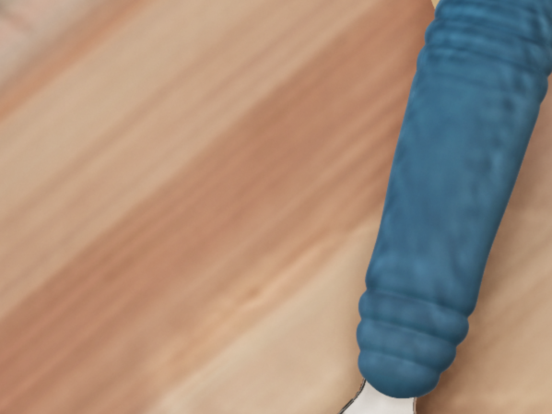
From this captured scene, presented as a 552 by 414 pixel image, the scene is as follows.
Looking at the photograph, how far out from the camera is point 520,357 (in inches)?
14.87

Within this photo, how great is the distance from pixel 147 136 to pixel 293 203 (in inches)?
1.19

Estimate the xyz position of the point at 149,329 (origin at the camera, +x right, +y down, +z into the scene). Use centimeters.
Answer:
(-2.2, 2.2, 38.4)

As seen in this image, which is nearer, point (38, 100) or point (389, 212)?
point (389, 212)

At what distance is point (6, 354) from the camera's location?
1.259ft

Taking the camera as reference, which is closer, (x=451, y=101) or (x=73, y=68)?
(x=451, y=101)

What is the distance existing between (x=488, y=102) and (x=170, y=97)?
0.222ft

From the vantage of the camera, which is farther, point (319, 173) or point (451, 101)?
point (319, 173)

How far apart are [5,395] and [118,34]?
2.86 inches

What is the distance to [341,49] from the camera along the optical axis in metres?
0.403

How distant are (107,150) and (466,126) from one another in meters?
0.073

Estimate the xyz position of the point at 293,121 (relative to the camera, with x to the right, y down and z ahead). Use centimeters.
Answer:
(0.3, -1.6, 39.8)

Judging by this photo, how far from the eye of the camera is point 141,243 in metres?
0.390

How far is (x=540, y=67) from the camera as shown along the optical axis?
36.7 cm

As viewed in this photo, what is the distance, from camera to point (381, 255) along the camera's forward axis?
0.363 meters

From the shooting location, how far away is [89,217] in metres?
0.393

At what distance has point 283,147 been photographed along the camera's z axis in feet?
1.299
